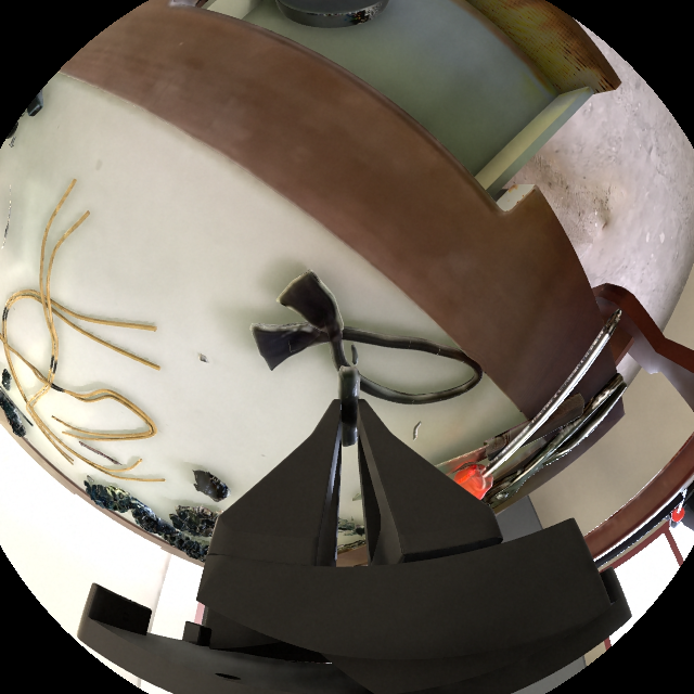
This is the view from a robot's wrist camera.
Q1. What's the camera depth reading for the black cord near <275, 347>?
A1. 14 cm

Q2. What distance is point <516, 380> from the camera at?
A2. 15 cm

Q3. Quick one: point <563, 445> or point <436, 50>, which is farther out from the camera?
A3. point <563, 445>

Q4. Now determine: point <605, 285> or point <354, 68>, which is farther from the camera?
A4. point <605, 285>

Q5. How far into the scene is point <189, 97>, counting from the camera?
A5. 7 cm

